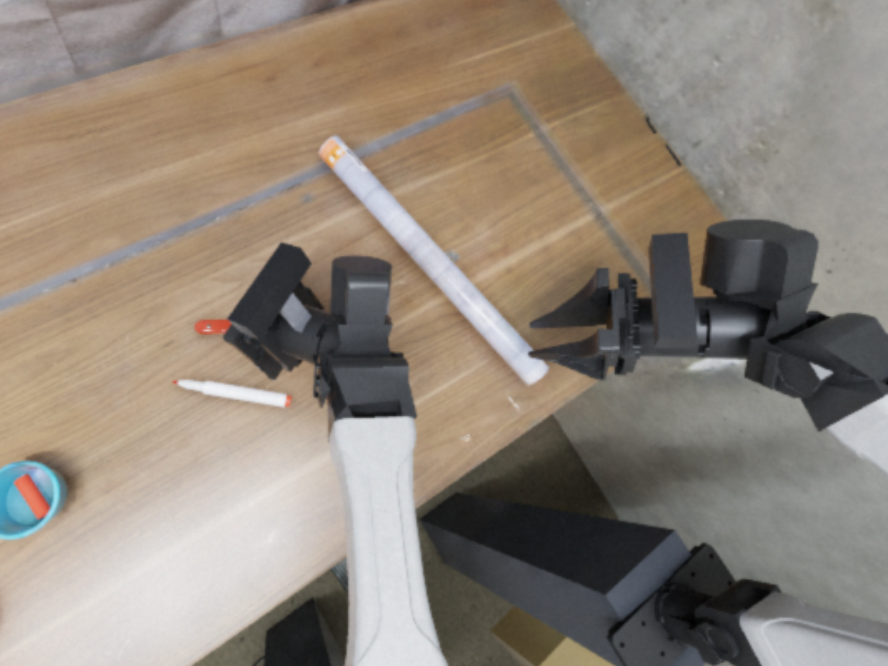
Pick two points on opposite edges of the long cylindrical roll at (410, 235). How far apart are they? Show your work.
True span ≈ 44.5 cm
Endpoints: (325, 141), (539, 378)
Apparent span = √((539 - 325)² + (378 - 141)²) = 319 px
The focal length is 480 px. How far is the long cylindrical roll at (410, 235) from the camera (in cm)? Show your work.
Distance = focal length · true span / apparent span = 480 · 44.5 / 319 = 67.0 cm
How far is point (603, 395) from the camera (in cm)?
134.5
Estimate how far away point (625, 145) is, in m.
0.856
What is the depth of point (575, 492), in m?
1.552
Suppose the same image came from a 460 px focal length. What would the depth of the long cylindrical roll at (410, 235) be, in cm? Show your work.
Distance = focal length · true span / apparent span = 460 · 44.5 / 319 = 64.2 cm
